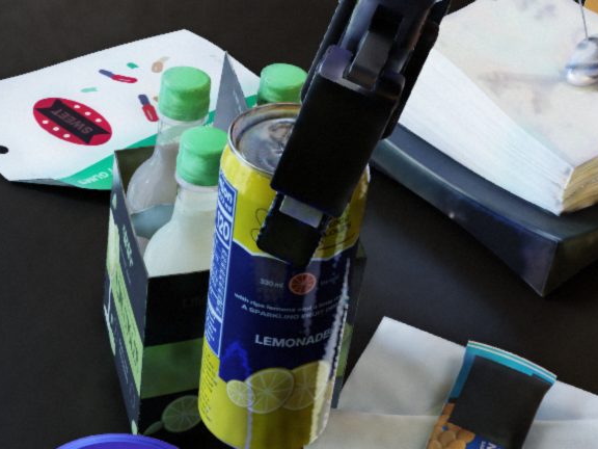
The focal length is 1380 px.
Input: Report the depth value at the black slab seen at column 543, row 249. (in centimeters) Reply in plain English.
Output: The black slab seen at column 543, row 249 has a depth from the camera of 83.8 centimetres.
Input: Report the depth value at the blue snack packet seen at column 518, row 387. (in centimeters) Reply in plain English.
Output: The blue snack packet seen at column 518, row 387 has a depth from the camera of 74.4 centimetres.
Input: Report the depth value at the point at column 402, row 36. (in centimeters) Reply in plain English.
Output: The point at column 402, row 36 has a depth from the camera of 44.3 centimetres.
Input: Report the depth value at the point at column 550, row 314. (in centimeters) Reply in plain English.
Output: The point at column 550, row 314 has a depth from the camera of 83.9 centimetres.
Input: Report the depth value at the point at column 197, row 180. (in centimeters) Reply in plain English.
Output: The point at column 197, row 180 has a depth from the camera of 63.1 centimetres.
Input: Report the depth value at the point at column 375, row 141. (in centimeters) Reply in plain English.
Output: The point at column 375, row 141 has a depth from the camera of 43.5 centimetres.
